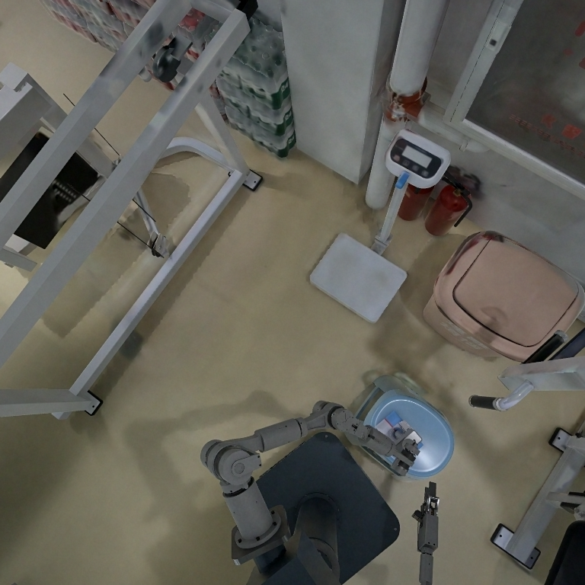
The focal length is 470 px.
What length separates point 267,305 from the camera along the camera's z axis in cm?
242.1

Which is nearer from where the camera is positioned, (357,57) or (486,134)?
(486,134)

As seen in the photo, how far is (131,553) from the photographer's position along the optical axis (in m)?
2.226

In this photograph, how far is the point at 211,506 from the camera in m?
2.242

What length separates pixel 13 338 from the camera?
4.632 feet

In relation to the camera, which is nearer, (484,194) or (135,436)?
(484,194)

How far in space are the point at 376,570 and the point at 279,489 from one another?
62.2 cm

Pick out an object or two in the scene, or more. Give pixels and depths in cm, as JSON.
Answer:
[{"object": "red fire extinguisher", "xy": [456, 204], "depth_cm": 206.3}, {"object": "white scale platform", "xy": [369, 276], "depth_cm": 231.4}, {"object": "pink trash bin", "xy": [493, 318], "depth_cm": 175.9}]

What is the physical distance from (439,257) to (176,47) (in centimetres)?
156.1

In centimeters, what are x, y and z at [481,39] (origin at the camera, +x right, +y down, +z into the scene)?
(45.9, -61.3, 114.1)

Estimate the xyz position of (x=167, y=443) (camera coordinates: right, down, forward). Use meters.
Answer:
(-0.614, 0.745, 2.317)

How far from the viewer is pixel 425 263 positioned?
2404 mm

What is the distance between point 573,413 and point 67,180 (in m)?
2.682

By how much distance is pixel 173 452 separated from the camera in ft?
7.569

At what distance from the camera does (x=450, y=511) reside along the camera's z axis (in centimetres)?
216.0

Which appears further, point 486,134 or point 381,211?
point 381,211

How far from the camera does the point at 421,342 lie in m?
2.325

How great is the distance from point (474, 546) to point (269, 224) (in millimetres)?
1825
